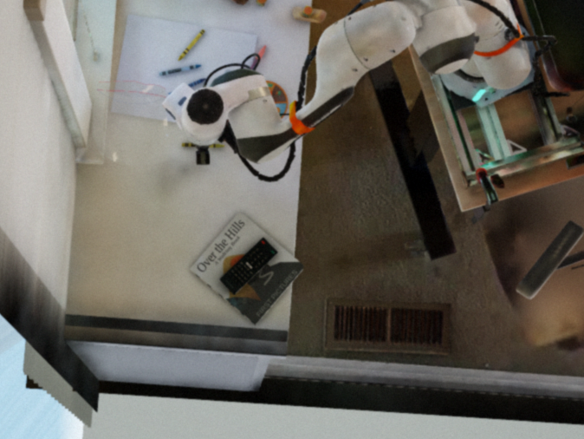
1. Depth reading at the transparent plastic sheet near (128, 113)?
12.3 feet
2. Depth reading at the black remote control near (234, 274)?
12.3 feet
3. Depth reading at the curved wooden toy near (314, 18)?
12.6 feet
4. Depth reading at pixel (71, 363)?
13.0 feet
